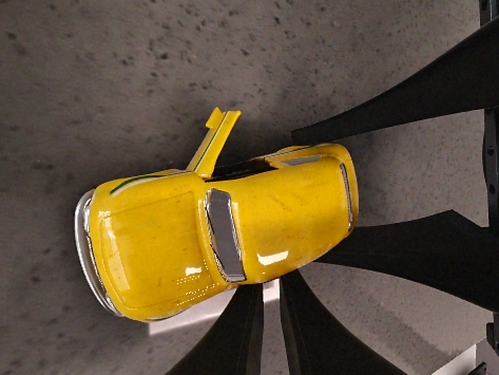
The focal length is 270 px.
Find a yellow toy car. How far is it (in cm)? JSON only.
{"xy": [290, 212], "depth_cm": 7.8}
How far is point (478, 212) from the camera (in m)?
0.224
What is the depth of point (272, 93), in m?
0.119
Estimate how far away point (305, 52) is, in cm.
12.6
